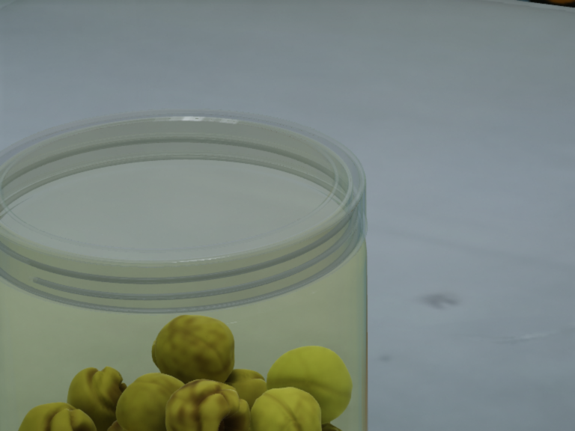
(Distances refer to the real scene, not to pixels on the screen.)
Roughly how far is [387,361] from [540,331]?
0.181ft

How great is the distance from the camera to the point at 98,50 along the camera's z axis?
102.0 centimetres

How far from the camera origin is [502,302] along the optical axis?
0.781m

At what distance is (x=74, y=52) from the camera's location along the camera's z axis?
1.017 m

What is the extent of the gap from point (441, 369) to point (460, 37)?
317 mm

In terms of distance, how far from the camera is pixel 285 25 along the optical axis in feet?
3.432

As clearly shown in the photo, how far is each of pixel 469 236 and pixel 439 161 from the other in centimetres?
7.0

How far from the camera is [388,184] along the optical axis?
34.48 inches

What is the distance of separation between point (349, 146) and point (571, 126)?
9.1cm

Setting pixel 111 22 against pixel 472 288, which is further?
pixel 111 22

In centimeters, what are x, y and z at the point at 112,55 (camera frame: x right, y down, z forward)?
(-7.7, -7.0, 101.3)

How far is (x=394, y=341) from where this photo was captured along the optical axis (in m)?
0.756

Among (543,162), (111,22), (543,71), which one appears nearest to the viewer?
(543,162)

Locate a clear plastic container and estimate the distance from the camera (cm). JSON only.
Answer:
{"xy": [71, 187], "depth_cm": 57.2}

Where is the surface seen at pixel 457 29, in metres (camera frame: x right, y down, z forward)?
(0.076, -0.084, 1.036)

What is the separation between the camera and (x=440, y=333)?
2.496 feet

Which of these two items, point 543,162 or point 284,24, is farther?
point 284,24

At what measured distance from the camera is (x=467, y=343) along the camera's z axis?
0.753m
